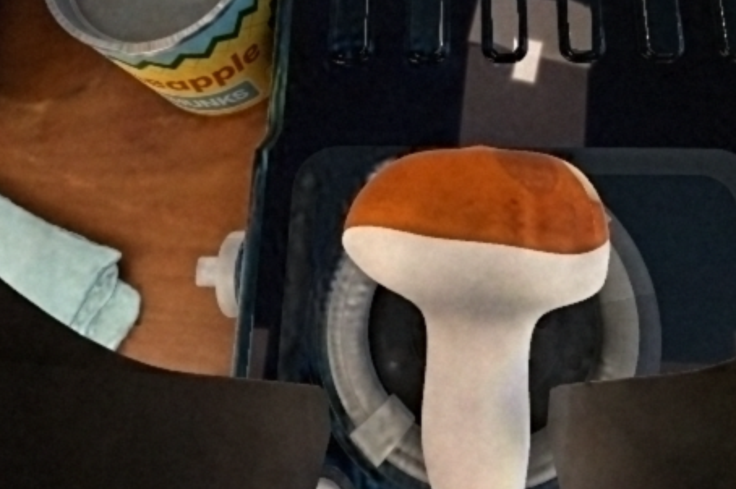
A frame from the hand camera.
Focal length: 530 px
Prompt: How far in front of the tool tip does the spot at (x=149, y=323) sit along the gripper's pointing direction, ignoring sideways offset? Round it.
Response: 8 centimeters

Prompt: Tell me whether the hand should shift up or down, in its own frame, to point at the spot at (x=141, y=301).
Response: Down

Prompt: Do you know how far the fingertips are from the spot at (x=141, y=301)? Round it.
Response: 14 centimeters

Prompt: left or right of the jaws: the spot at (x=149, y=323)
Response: Left

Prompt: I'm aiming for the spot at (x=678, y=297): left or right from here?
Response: Right

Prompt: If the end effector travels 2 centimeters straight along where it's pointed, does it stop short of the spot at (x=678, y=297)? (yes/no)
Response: Yes

